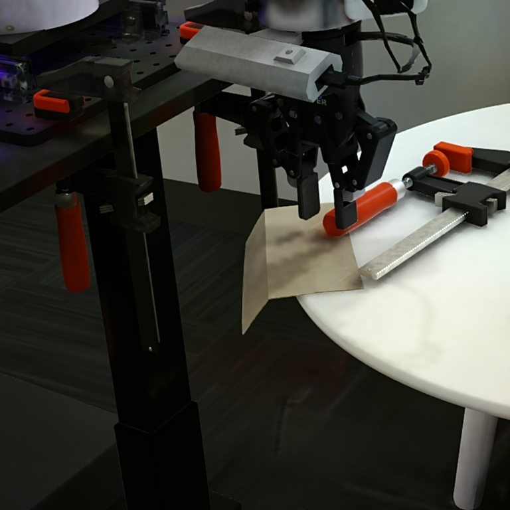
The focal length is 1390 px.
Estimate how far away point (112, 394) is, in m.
2.389
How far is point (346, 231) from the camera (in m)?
1.181
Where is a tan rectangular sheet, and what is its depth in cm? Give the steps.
Position in the image: (311, 259)
Edges: (243, 275), (349, 235)
Size in the image = sqrt((349 - 243)^2 + (275 - 235)^2) = 113 px
True size: about 9.7 cm
Distance from the camera = focal length * true size / size in the image = 1390 * 9.7 / 113 = 119.3 cm
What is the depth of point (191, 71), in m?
1.072
